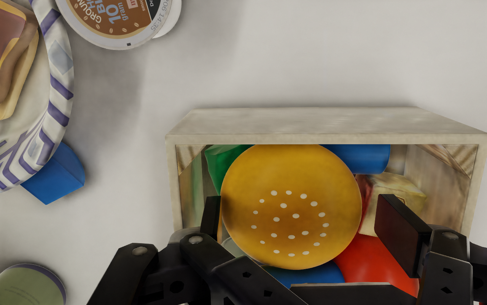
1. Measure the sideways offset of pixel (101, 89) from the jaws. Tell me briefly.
11.1 centimeters left.
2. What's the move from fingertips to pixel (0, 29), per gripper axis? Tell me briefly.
Travel 15.0 centimeters left, 8.7 centimeters up and 2.3 centimeters forward.
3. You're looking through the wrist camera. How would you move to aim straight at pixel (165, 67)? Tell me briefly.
I'd say 7.2 centimeters left and 6.7 centimeters up.
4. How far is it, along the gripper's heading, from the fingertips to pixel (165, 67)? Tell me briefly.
About 3.8 centimeters along the axis.
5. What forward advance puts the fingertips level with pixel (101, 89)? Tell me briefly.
Estimated 4.1 centimeters.
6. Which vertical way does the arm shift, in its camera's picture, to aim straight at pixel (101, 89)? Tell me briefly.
Move the hand up.
